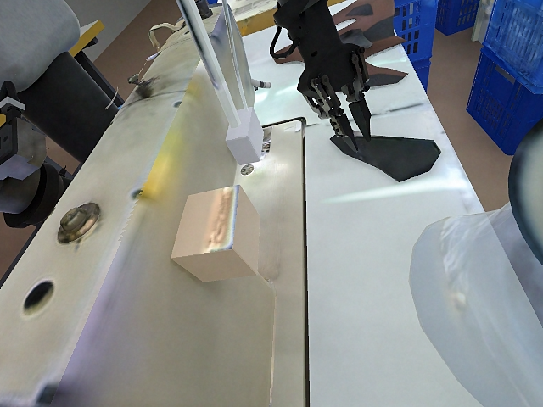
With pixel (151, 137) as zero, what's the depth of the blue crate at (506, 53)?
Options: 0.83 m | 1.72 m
0.83 m
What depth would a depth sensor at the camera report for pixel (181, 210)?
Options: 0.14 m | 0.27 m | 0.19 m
0.19 m
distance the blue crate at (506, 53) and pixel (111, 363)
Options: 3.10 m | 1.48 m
1.48 m
